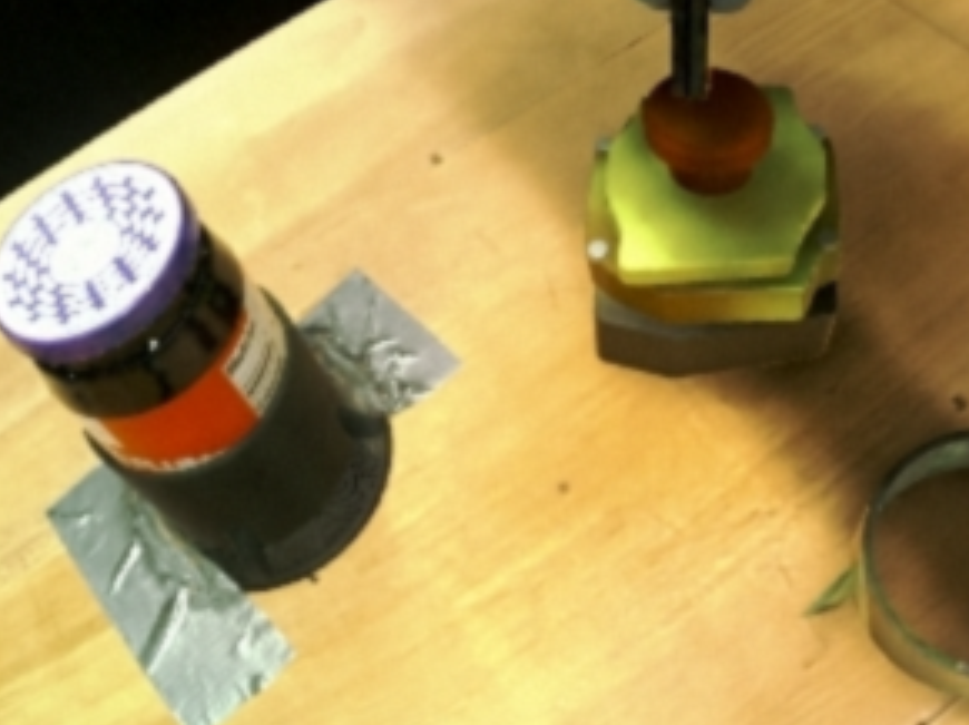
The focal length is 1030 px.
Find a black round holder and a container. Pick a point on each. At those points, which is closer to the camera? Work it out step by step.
Black round holder: at (192, 579), depth ≈ 36.3 cm
Container: at (162, 395), depth ≈ 28.7 cm
Compare the depths: 28.7 < 36.3
Closer to the camera: container
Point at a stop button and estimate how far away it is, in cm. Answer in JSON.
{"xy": [686, 285], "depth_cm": 32.1}
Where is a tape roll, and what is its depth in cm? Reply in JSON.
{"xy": [893, 643], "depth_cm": 26.8}
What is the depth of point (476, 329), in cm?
39.5
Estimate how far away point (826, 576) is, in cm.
30.1
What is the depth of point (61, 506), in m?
0.404
